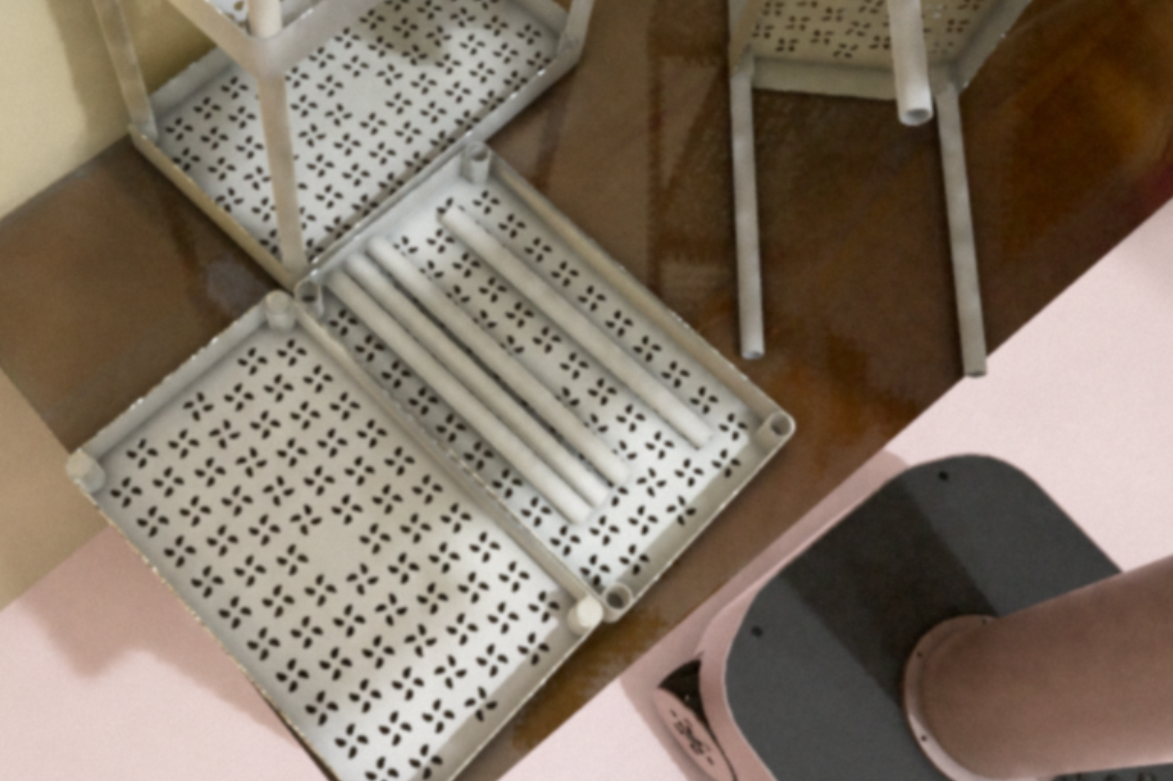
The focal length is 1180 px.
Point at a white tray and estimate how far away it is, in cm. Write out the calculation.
Location: (702, 365)
Edge pixels: (395, 205), (704, 527)
Apparent size = √((704 − 395)² + (527 − 205)²) = 446 px
Physical size ≈ 33.2 cm
Depth = focal length × physical size / apparent size = 1180 × 33.2 / 446 = 87.8 cm
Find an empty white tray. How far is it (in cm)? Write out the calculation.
Location: (516, 682)
Edge pixels: (158, 383), (501, 726)
Apparent size = √((501 − 158)² + (726 − 383)²) = 485 px
Physical size ≈ 33.1 cm
Depth = focal length × physical size / apparent size = 1180 × 33.1 / 485 = 80.5 cm
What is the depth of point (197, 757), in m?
1.441
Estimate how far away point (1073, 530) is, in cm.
139.4
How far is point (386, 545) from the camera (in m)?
0.809
